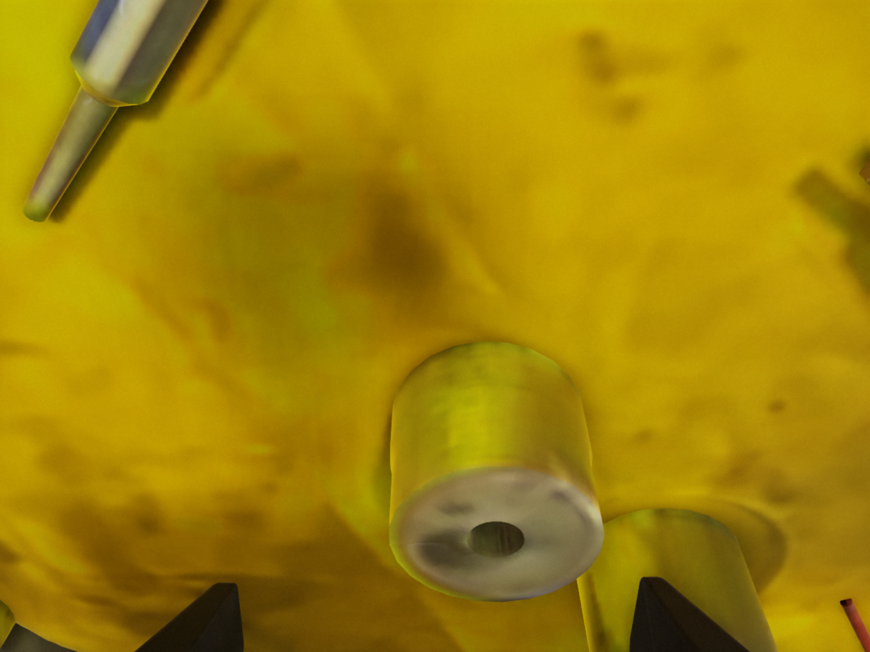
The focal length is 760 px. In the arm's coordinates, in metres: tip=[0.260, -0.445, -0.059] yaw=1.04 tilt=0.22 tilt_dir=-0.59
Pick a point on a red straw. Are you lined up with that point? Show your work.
Red straw: at (866, 642)
Spot straight below the gripper: (438, 570)
Gap right in the image ≈ 0.093 m
Gap up in the image ≈ -0.051 m
Image right, in the arm's axes = (cos(yaw), sin(yaw)) = (cos(1.04), sin(1.04)) = (0.506, 0.862)
Image up, in the arm's axes = (-sin(yaw), cos(yaw)) = (-0.862, 0.506)
Move = gap right × image right + gap up × image up = 0.093 × (0.506, 0.862) + (-0.051) × (-0.862, 0.506) = (0.091, 0.054) m
Goal = tip + move = (0.260, -0.445) + (0.091, 0.054) = (0.351, -0.391) m
Distance to move = √(0.091² + 0.054²) = 0.106 m
Lined up (within 0.02 m)? 0.106 ≥ 0.02, so no
